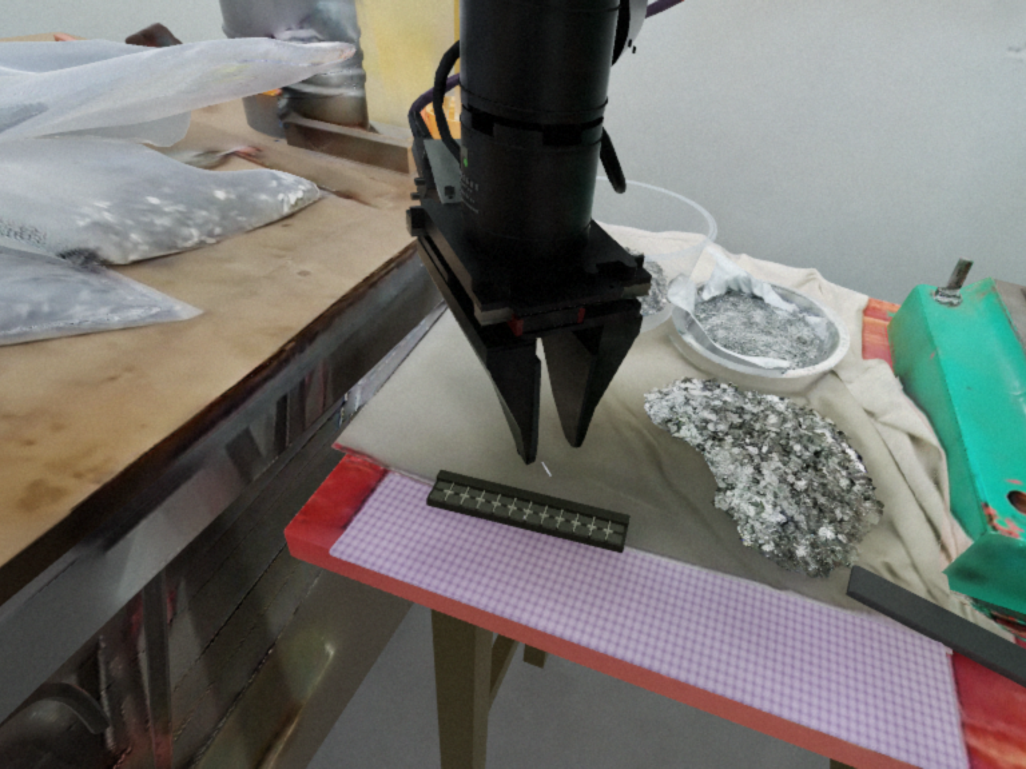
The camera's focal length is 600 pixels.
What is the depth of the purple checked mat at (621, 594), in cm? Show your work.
True size ~ 26.2 cm
Edge pixels: (368, 504), (954, 713)
Apparent size = sqrt((954 - 368)**2 + (713 - 504)**2) = 622 px
Distance = focal length * true size / apparent size = 600 * 26.2 / 622 = 25.3 cm
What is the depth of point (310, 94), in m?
0.525
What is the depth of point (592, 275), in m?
0.253
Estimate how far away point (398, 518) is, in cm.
27.2
